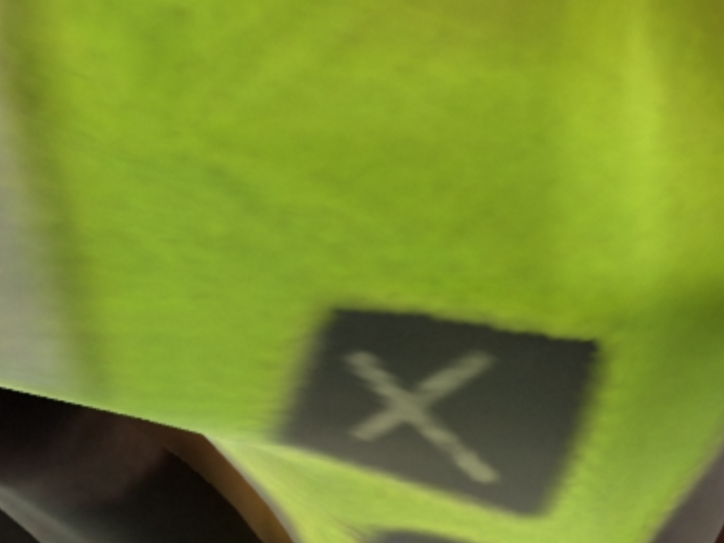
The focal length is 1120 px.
Point (x=407, y=270) closer than point (x=505, y=534)?
[A] No [B] Yes
-> B
Point (x=97, y=443) closer than point (x=624, y=91)?
[A] No [B] Yes
-> A
Where along the depth axis is point (x=686, y=274), counting from the camera?
[A] 0.181 m [B] 0.073 m [C] 0.115 m [D] 0.285 m
-> B
